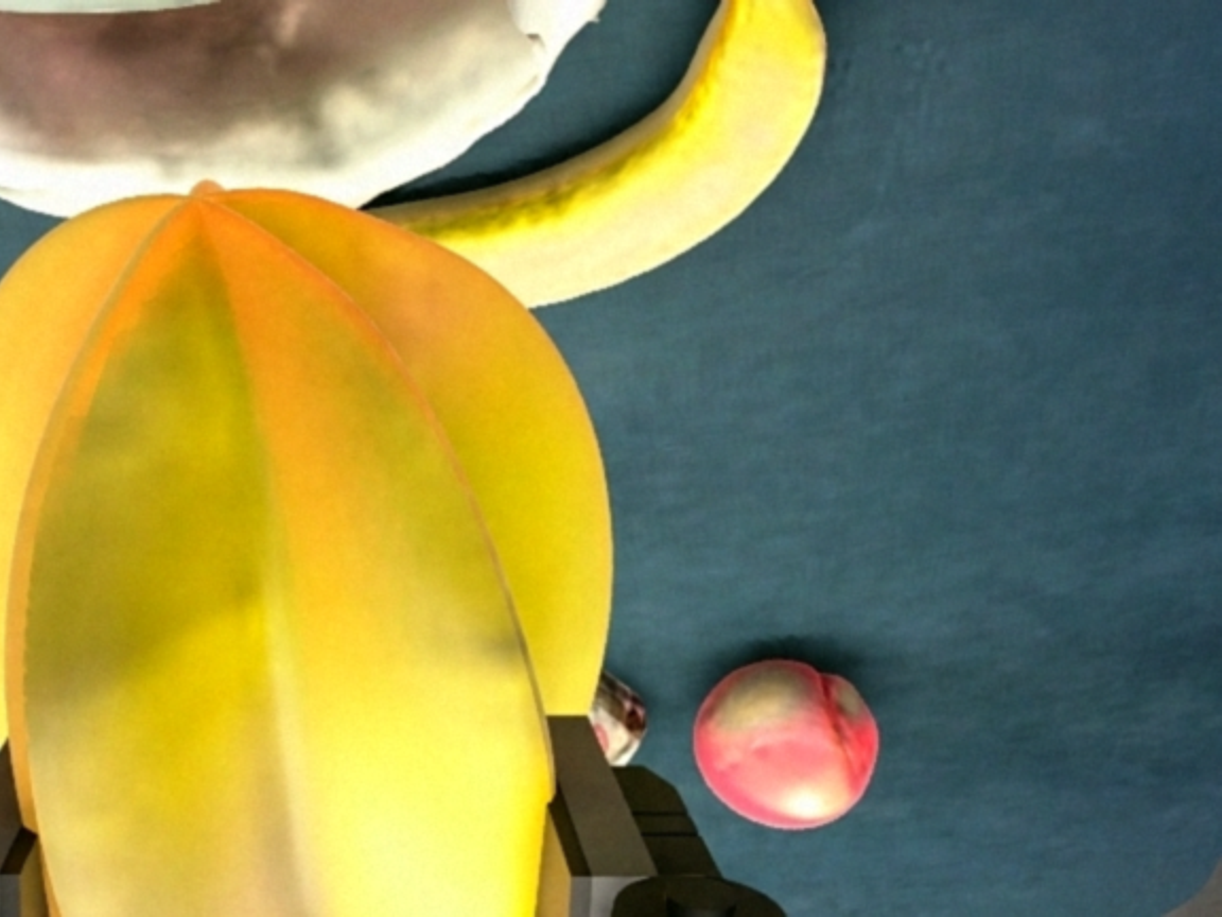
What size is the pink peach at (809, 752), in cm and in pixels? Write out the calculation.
Actual size: about 7.2 cm
Endpoints: (698, 715), (871, 773)
Apparent size = sqrt((871 - 698)^2 + (773 - 715)^2) = 182 px
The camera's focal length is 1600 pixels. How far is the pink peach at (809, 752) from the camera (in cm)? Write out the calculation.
Depth = focal length * actual size / apparent size = 1600 * 7.2 / 182 = 63.3 cm
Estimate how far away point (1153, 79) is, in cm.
45.7
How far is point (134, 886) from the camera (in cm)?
12.8
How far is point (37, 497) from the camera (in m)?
0.119
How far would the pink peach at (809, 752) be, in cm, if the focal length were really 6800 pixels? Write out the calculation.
Depth = focal length * actual size / apparent size = 6800 * 7.2 / 182 = 269.0 cm
